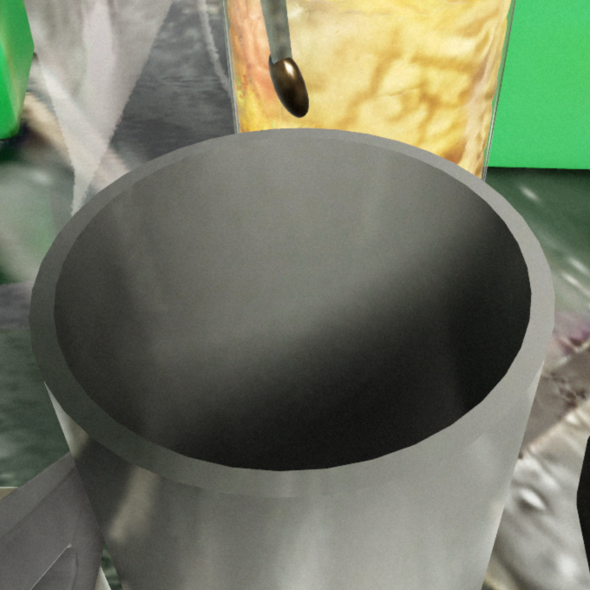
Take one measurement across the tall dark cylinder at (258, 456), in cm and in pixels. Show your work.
Physical size ~ 4.0 cm
Edges: (51, 399), (499, 523)
Size in the image = sqrt((499 - 51)**2 + (523 - 399)**2) = 465 px
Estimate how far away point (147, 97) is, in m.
0.386
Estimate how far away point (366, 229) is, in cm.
9.0
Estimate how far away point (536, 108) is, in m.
0.314
